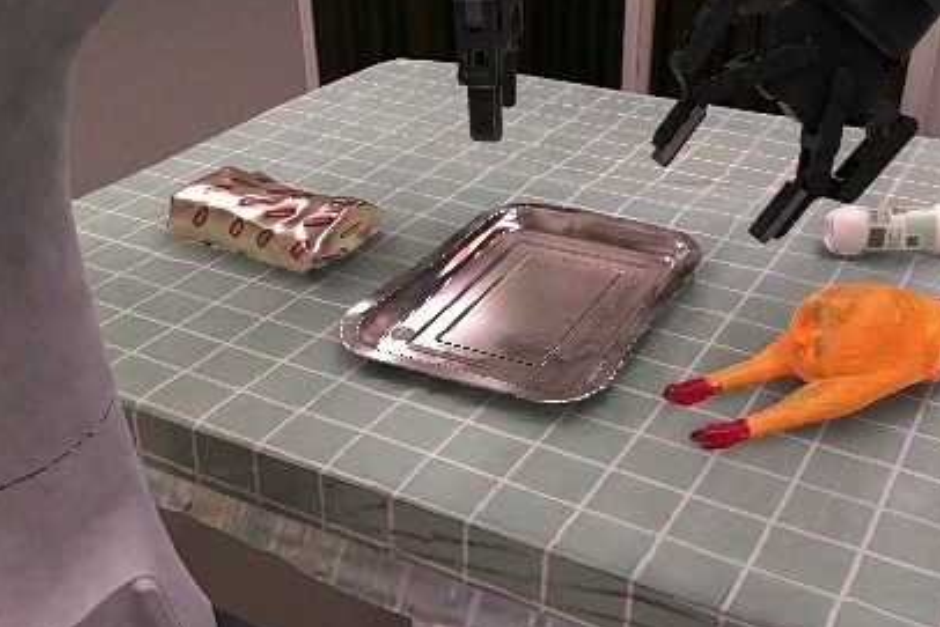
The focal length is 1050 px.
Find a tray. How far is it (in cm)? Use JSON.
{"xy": [522, 269], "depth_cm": 79.7}
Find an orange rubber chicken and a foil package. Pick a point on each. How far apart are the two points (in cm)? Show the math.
Orange rubber chicken: pixel (850, 332), depth ≈ 61.3 cm
Foil package: pixel (239, 220), depth ≈ 80.3 cm
Offset across the image ≈ 42.1 cm
Depth offset = 80.3 - 61.3 = 19.0 cm
Total distance = √(offset across the image² + depth offset²) = √(42.1² + 19.0²) = 46.2 cm
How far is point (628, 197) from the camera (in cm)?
90.7
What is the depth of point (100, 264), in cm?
80.8
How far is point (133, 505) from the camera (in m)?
0.406
